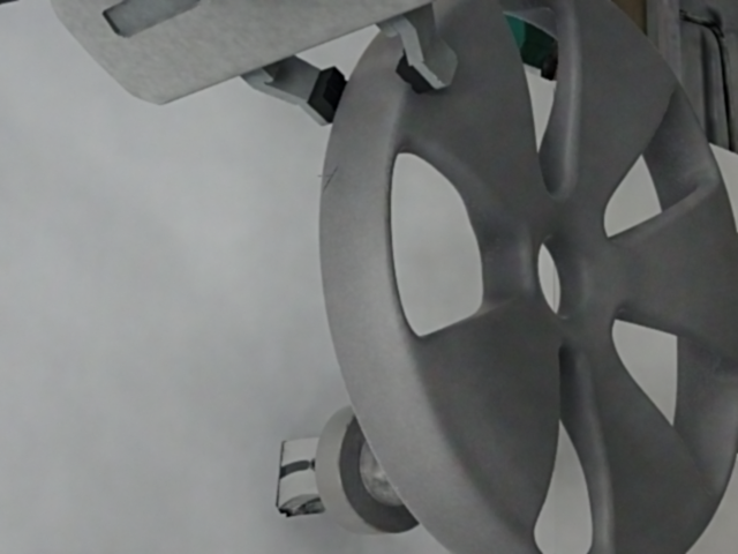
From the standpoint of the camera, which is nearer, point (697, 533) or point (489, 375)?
point (489, 375)

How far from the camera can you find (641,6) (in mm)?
1574

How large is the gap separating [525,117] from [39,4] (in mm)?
276

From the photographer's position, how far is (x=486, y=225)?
612 mm

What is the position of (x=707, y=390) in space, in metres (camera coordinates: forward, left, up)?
(0.726, -0.180, -0.060)

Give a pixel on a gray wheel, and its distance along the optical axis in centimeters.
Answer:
[473,450], 54.3 centimeters

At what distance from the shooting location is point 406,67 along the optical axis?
1.777ft

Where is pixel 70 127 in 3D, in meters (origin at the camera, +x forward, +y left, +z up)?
(0.716, 0.156, 0.078)

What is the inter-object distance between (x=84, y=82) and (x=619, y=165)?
284 millimetres

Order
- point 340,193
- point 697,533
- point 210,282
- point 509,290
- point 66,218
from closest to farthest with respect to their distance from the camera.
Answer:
point 340,193 → point 509,290 → point 697,533 → point 66,218 → point 210,282

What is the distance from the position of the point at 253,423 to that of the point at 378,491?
0.097 metres

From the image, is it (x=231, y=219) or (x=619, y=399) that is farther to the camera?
(x=231, y=219)

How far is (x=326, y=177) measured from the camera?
1.832 feet

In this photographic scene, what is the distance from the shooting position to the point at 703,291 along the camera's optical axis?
0.699m

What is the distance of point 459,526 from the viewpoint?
556 millimetres

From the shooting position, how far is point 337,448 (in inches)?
27.04

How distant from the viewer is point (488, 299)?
619mm

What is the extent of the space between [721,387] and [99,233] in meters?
0.337
